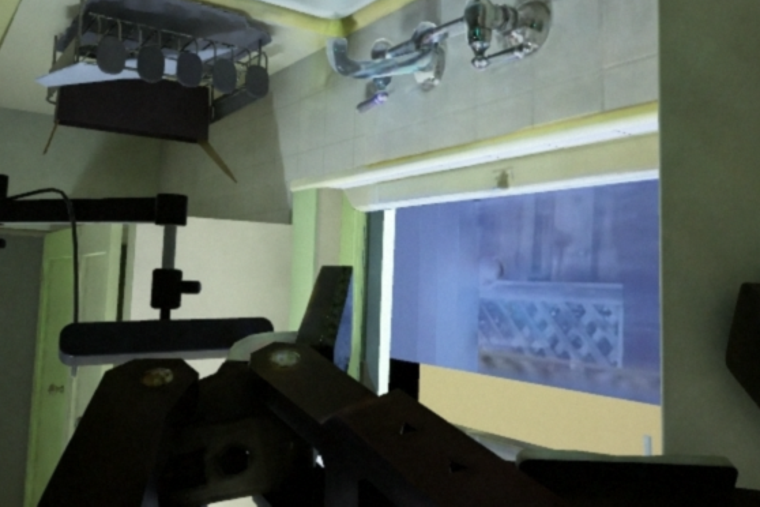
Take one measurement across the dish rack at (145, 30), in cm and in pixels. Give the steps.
Real size ≈ 38.2 cm
Edge pixels: (72, 20), (269, 82)
Apparent size = sqrt((269 - 72)^2 + (82 - 20)^2) = 207 px
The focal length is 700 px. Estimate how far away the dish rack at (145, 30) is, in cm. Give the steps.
Depth = focal length * real size / apparent size = 700 * 38.2 / 207 = 129.2 cm
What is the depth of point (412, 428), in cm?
9.0
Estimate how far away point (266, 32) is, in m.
1.256
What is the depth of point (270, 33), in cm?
131.0
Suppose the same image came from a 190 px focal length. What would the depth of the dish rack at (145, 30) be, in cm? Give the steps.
Depth = focal length * real size / apparent size = 190 * 38.2 / 207 = 35.1 cm
